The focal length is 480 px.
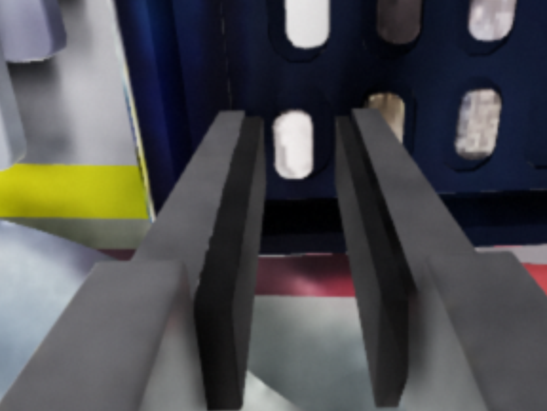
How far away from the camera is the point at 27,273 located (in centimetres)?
8.3

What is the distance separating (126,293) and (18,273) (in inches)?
2.36

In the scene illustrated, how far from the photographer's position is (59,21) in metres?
0.078

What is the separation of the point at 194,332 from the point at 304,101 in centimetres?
5.5

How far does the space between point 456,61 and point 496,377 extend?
66 mm

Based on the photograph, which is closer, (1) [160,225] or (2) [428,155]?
(1) [160,225]

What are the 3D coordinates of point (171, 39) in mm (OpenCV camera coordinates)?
(-17, -29, 82)

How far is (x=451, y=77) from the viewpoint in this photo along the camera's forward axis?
0.264 ft

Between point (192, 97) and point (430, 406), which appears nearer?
point (430, 406)

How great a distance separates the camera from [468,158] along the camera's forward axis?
3.45 inches

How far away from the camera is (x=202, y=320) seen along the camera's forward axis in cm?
3.9

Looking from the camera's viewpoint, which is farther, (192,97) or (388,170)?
(192,97)

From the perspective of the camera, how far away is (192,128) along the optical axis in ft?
0.302

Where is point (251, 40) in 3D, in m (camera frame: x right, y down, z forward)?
(-0.004, -0.028, 0.079)

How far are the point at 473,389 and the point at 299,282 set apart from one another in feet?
0.300

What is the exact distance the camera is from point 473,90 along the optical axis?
8.2cm

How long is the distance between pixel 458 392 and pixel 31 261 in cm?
7.5

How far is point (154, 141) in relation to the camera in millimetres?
86

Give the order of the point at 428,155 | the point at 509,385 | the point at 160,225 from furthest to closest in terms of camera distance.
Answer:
the point at 428,155, the point at 160,225, the point at 509,385

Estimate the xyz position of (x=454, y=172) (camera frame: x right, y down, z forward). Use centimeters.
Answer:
(3.5, -0.7, 8.9)

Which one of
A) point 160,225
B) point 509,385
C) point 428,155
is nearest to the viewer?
point 509,385

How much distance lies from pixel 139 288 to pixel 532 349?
25 mm

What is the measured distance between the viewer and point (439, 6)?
0.075m
